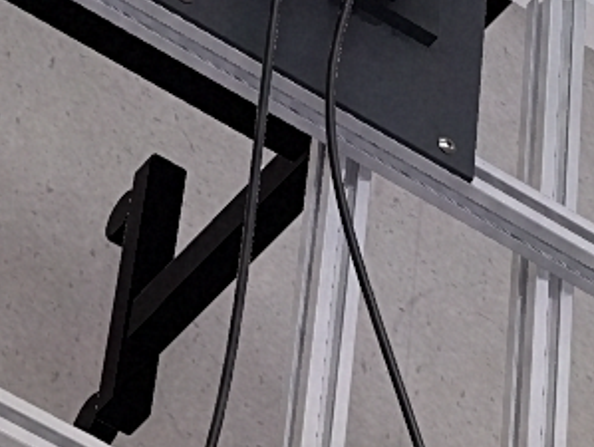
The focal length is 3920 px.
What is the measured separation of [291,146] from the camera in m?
2.375

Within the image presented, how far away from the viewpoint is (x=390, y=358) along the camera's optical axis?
147.7cm

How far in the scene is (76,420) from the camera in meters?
2.508

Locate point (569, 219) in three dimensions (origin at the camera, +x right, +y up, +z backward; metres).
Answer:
(0.115, 0.002, -1.651)

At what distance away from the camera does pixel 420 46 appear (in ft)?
5.429

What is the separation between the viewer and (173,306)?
246.3 cm

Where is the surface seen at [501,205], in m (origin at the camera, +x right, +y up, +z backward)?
(0.085, 0.007, -1.630)

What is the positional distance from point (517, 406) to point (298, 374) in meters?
0.115

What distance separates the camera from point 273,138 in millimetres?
2371

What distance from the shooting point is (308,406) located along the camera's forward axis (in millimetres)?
1512

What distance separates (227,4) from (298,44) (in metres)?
0.035

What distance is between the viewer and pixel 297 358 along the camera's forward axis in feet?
5.070

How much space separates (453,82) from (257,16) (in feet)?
0.334

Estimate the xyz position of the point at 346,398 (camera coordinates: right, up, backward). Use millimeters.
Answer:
(19, -68, -1528)

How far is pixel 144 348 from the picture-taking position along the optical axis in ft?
8.173

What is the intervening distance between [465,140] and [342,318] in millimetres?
119
